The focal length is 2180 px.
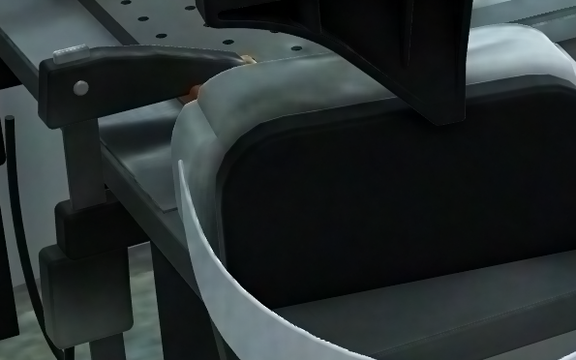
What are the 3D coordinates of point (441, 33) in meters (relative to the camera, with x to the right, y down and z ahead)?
(0.058, -0.055, 0.818)

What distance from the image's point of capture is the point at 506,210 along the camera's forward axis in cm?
87.3

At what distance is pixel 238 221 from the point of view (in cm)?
84.4

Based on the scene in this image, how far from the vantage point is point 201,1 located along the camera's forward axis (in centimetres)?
77.4

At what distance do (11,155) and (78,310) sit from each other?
415 mm

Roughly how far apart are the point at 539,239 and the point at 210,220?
13.5cm

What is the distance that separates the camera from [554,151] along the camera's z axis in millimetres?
866

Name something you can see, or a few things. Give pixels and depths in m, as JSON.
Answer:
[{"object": "headset", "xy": [306, 169], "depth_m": 0.842}]

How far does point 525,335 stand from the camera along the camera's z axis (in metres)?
0.857

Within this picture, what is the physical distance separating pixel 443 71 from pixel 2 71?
0.404m

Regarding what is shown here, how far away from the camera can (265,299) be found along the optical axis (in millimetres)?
863

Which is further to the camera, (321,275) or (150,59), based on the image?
(150,59)

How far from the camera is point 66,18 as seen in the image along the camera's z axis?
1.143 metres

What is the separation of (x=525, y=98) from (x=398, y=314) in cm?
9.8

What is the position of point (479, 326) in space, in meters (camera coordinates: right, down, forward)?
(0.074, 0.057, 0.846)

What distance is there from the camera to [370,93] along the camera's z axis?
0.858 meters
